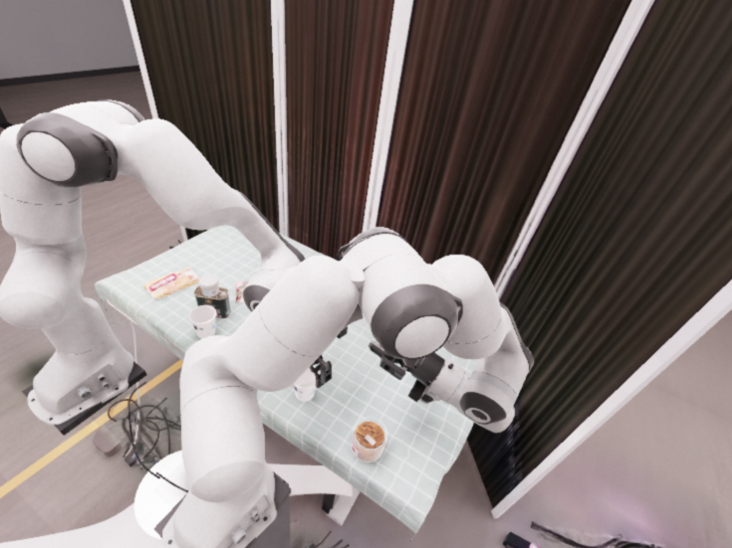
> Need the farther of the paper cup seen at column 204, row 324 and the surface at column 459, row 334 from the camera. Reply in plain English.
The paper cup seen at column 204, row 324 is more distant.
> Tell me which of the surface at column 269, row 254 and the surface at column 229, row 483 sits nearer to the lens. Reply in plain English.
Pretty sure it's the surface at column 229, row 483.
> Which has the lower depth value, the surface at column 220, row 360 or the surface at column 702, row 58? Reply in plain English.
Looks like the surface at column 220, row 360.
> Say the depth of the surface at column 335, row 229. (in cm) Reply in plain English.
Somewhere near 156.0 centimeters.
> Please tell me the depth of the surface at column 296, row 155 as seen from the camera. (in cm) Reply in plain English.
Maybe 153.6 centimeters.
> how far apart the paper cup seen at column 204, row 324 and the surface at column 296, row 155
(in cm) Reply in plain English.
Looks like 85.9 centimeters.
